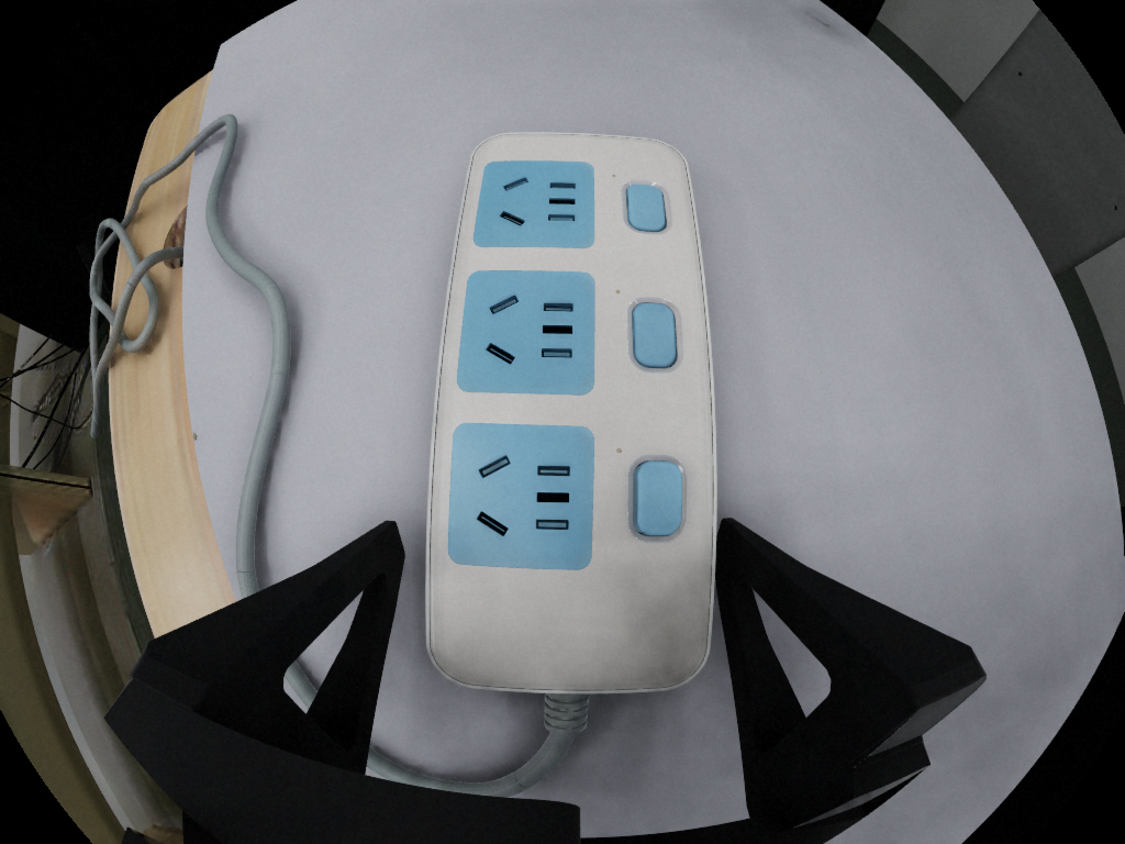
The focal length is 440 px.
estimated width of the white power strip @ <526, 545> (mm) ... 71
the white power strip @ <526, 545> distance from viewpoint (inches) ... 3.9
